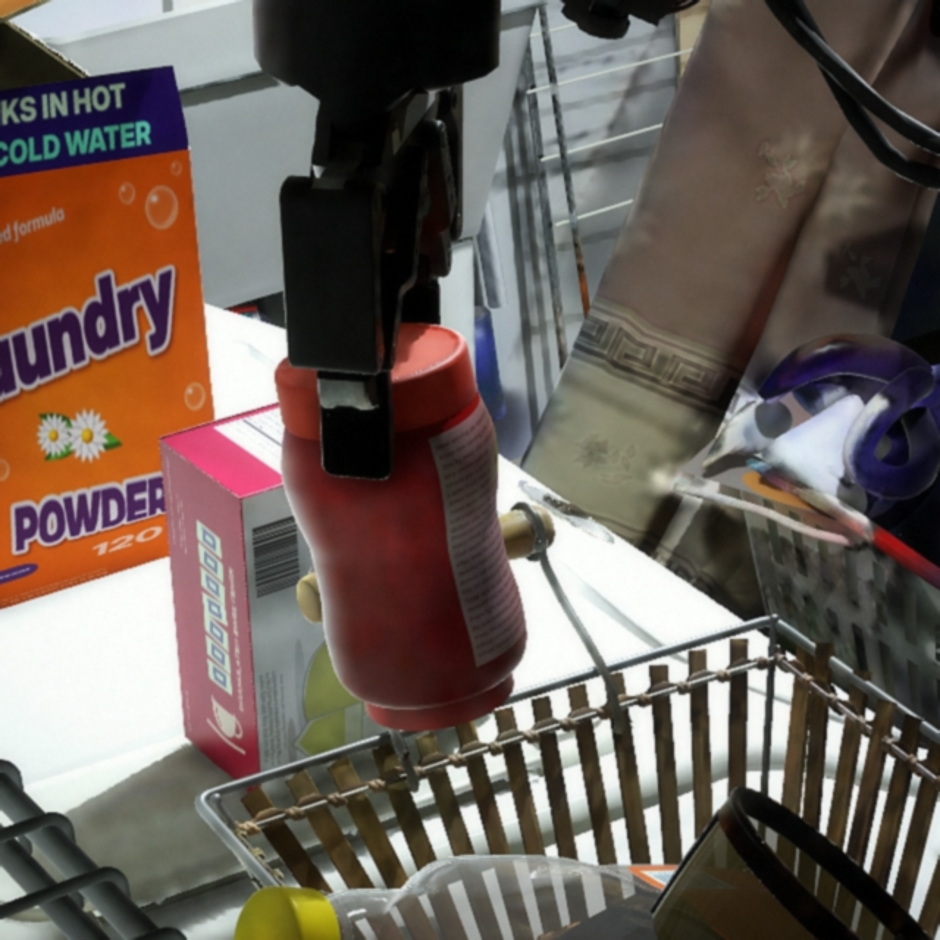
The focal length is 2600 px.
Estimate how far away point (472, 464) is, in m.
0.81
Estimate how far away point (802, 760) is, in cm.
101.6
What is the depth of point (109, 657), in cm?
122.0
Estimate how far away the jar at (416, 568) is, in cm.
84.4
